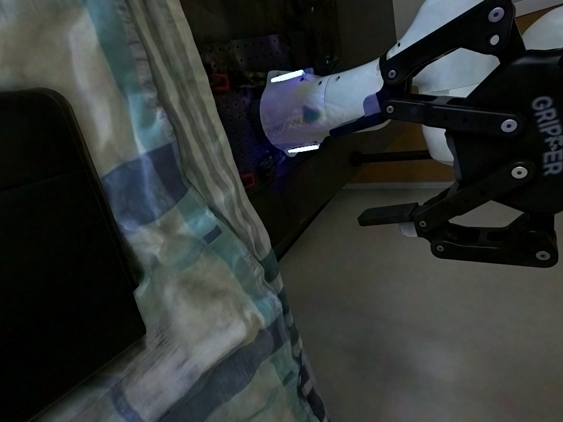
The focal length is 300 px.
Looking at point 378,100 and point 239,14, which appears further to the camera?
point 239,14

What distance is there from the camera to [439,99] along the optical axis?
18.2cm

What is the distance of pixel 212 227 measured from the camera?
325 millimetres

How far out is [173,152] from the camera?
280mm

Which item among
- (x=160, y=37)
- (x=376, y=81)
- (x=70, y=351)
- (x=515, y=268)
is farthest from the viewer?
(x=515, y=268)

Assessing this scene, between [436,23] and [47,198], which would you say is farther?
[436,23]

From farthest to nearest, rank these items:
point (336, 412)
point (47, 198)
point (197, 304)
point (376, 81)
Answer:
point (336, 412)
point (376, 81)
point (197, 304)
point (47, 198)

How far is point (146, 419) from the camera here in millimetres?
280

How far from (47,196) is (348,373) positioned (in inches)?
51.12

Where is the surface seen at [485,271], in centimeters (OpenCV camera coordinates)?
(93.1, 28.1, 149.2)

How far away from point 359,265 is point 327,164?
972 millimetres

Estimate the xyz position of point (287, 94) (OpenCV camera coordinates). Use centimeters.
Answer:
(0.8, -22.5, 58.9)

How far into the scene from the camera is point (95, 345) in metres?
0.244

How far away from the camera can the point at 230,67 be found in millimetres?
590

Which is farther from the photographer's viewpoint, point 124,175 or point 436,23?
point 436,23

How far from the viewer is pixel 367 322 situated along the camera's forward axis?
1.423 metres

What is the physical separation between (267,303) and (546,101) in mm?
354

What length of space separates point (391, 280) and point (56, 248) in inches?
62.84

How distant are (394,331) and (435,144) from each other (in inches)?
42.80

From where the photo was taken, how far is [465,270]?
152.8cm

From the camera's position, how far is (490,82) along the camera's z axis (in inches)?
6.27

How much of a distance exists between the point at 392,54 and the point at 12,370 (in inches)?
22.16

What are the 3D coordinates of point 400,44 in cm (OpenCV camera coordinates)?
(17.0, -24.3, 45.8)
